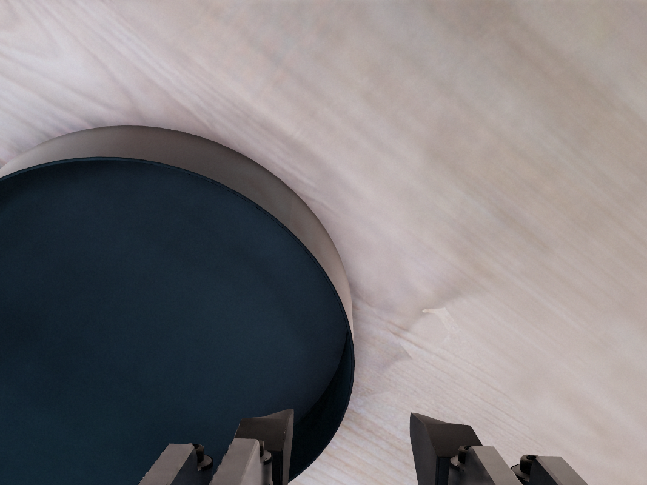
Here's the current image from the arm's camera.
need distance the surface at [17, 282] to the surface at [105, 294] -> My estimate is 33 millimeters.
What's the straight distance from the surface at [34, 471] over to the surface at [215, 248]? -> It comes to 143 millimeters.
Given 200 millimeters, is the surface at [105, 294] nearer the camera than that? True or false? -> false
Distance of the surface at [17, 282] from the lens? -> Close to 278 millimeters.
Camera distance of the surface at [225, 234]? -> Roughly 265 millimeters.
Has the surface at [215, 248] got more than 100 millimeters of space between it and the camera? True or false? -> true
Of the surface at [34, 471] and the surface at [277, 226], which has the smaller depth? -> The surface at [277, 226] is closer to the camera.
